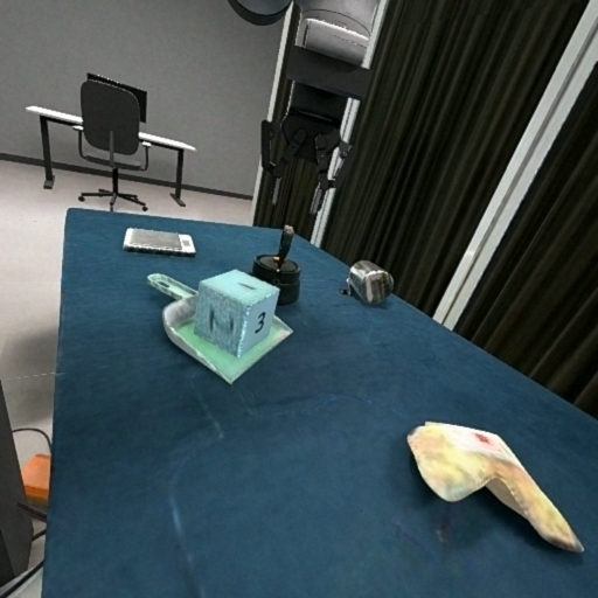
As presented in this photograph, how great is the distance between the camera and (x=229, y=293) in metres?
0.321

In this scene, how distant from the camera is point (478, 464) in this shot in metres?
0.234

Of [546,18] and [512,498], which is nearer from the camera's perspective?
[512,498]

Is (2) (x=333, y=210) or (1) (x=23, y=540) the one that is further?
(2) (x=333, y=210)

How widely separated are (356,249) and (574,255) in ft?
1.749

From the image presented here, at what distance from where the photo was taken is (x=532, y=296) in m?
0.651

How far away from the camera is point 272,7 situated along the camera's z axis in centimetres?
36.6

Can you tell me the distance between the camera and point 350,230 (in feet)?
3.250

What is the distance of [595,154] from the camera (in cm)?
55.7

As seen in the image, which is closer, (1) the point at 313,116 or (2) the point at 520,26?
(1) the point at 313,116

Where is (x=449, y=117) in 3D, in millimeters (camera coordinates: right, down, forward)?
(371, -449, 734)

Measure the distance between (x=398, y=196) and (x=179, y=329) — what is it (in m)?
0.735

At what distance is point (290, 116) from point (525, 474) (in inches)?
17.91

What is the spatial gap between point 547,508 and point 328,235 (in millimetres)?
927

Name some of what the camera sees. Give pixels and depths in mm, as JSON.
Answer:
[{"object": "silver metal pitcher", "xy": [374, 284], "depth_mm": 575}, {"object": "black kettle", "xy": [286, 298], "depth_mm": 469}, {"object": "light green dustpan", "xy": [173, 317], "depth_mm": 360}, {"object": "light blue cube", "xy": [220, 314], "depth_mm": 330}]

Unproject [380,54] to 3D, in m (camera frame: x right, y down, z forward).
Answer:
(0.232, -0.700, 0.849)

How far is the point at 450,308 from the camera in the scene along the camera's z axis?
780 millimetres

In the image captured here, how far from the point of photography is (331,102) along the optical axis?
36.5cm
